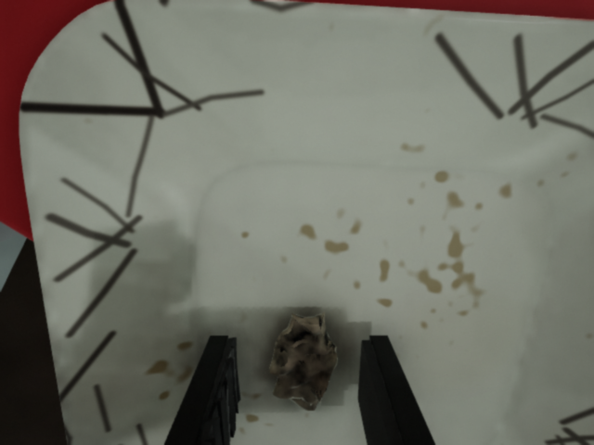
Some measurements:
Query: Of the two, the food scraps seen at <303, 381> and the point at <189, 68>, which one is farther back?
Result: Checking the food scraps seen at <303, 381> against the point at <189, 68>, the farther from the camera turns out to be the food scraps seen at <303, 381>.
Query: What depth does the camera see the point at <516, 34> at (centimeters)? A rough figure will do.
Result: From the viewpoint of this photo, the point at <516, 34> is 9 cm away.
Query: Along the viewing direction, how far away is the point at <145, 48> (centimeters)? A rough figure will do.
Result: The z-distance from the camera to the point at <145, 48> is 9 cm.
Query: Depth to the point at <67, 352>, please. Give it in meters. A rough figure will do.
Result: Seen from the camera, the point at <67, 352> lies at a depth of 0.12 m.
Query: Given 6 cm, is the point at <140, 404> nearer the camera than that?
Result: no
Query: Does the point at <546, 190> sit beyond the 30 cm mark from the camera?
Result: no
